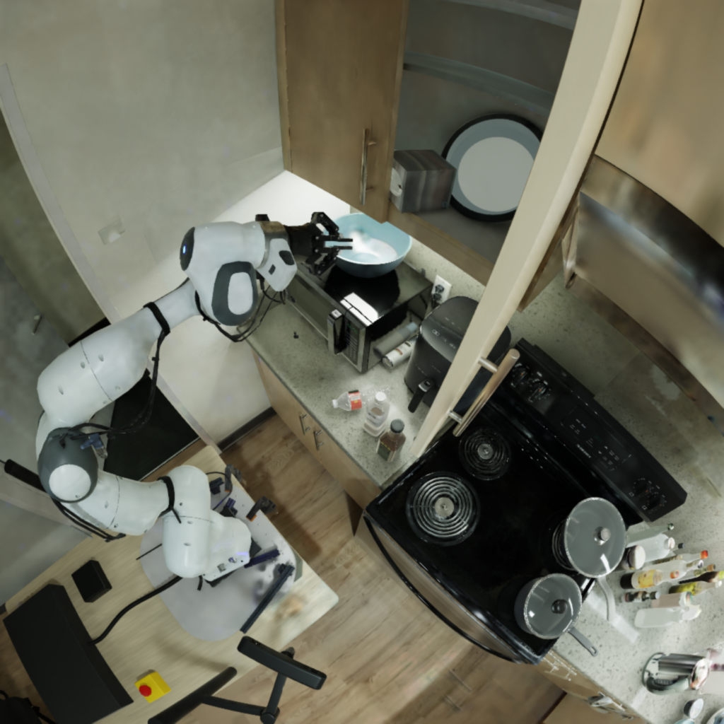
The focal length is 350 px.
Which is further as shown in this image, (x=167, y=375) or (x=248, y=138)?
(x=167, y=375)

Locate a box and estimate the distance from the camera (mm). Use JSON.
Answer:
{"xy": [433, 190], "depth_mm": 743}

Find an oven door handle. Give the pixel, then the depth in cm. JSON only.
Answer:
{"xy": [376, 541], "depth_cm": 98.0}

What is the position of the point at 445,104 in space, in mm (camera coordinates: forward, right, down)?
(780, 231, -707)

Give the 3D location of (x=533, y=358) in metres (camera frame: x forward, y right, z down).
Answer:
(0.952, 0.500, -0.009)

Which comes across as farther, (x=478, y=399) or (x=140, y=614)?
(x=140, y=614)

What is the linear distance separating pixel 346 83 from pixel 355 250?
65.4 centimetres

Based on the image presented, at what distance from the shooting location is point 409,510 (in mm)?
973

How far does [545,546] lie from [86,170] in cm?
166.0

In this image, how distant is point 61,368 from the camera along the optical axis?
0.384 m

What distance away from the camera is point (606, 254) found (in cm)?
39.6

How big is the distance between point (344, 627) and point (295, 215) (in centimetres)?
191.2

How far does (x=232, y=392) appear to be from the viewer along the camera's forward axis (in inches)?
65.69

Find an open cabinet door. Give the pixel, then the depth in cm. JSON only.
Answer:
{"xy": [561, 160], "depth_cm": 14.8}

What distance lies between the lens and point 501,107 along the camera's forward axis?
2.212ft

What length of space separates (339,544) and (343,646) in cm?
57.0

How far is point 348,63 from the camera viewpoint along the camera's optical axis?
59.1 cm

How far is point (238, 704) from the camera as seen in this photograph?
48.9cm

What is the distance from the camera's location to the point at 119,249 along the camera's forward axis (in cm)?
80.9

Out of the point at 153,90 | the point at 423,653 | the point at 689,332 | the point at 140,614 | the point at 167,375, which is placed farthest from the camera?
the point at 423,653
